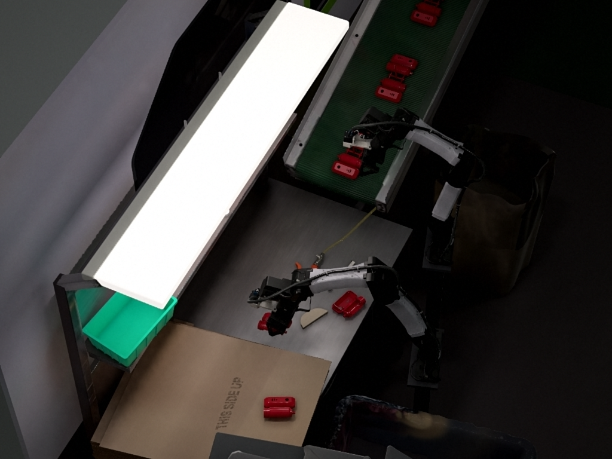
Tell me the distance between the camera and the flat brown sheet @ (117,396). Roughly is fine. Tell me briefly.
The flat brown sheet @ (117,396) sits about 14 ft away.
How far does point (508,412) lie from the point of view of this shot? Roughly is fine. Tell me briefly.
18 ft.
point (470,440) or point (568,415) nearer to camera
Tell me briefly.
Point (470,440) is closer.
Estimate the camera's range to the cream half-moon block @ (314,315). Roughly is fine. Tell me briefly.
Somewhere near 15 ft.
